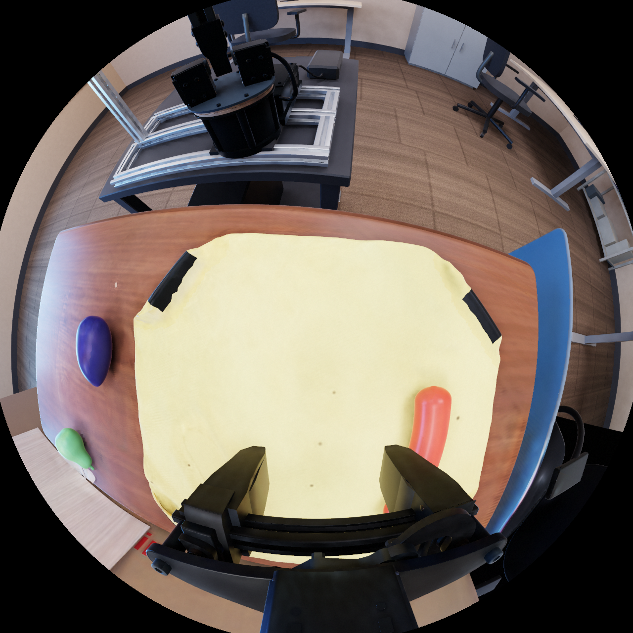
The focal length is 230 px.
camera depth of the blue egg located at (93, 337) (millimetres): 119
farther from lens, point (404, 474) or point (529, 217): point (529, 217)
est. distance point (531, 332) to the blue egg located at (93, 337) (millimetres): 386
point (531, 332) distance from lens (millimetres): 146
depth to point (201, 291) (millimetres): 149
